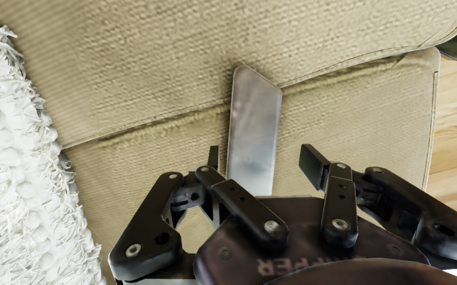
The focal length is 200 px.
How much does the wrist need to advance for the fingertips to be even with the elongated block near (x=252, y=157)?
Approximately 13 millimetres.

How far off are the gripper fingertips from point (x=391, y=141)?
Approximately 153 millimetres.

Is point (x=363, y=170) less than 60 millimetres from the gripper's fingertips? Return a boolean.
False

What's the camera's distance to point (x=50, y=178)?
Approximately 185 millimetres.

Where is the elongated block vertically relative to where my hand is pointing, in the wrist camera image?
Down 13 millimetres.

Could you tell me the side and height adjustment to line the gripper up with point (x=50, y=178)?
Left 195 millimetres and down 30 millimetres.

